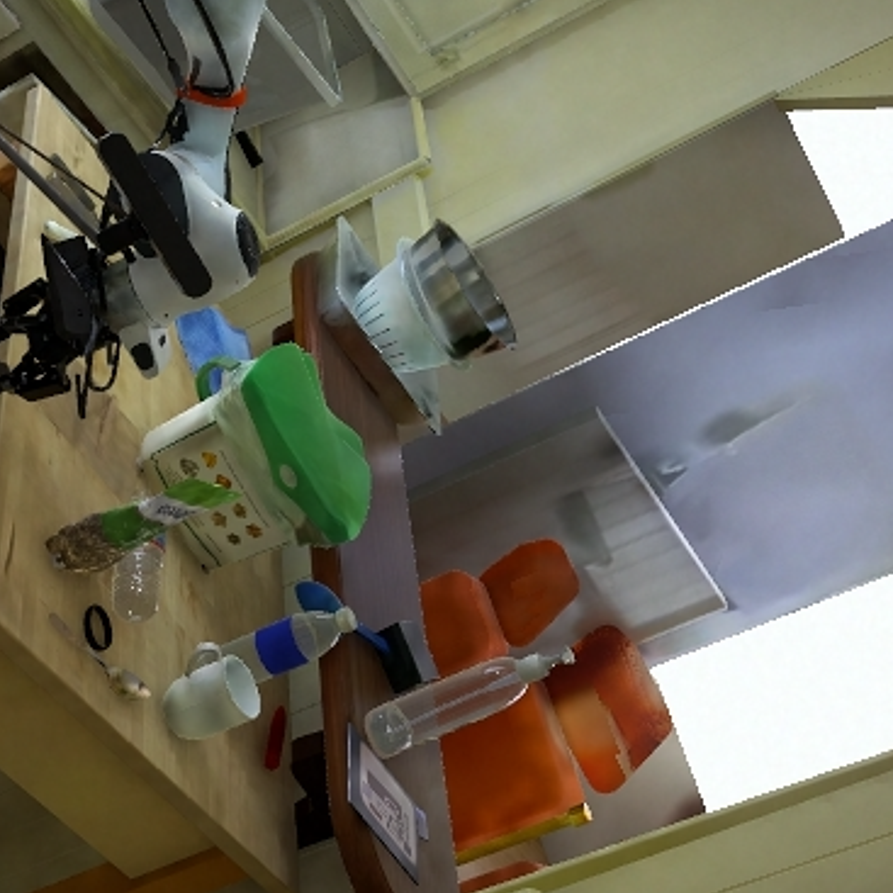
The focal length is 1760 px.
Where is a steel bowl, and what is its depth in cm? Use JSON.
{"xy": [444, 305], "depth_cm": 274.9}
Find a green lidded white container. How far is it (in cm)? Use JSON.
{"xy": [271, 410], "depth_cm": 224.6}
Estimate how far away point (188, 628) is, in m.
2.273
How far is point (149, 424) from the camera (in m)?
2.439
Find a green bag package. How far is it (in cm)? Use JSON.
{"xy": [159, 514], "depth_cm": 198.1}
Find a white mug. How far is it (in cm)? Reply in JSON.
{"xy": [237, 694], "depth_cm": 214.0}
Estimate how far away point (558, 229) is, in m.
2.938
